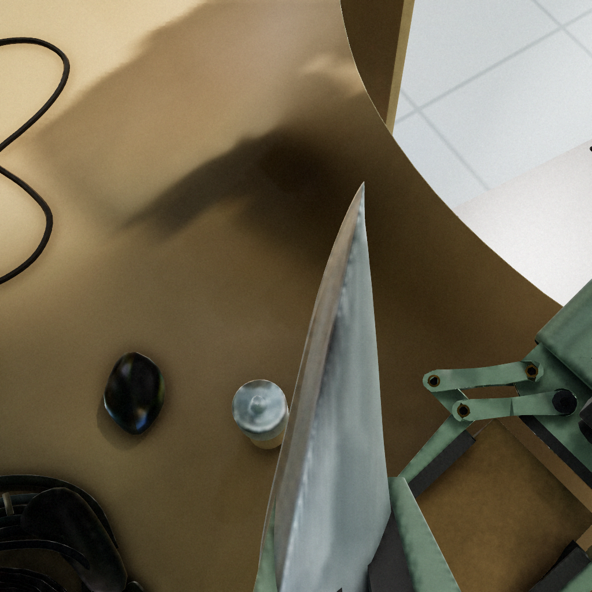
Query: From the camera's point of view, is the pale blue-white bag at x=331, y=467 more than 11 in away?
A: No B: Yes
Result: A: No
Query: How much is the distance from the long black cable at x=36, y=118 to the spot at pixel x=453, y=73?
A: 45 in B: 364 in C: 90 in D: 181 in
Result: A: 45 in
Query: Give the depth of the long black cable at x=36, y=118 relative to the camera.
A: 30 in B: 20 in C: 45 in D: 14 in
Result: B: 20 in
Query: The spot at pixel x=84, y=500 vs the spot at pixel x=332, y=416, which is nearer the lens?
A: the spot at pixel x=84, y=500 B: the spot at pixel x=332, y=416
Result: B: the spot at pixel x=332, y=416
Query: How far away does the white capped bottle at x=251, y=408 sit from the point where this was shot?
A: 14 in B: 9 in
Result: A: 14 in
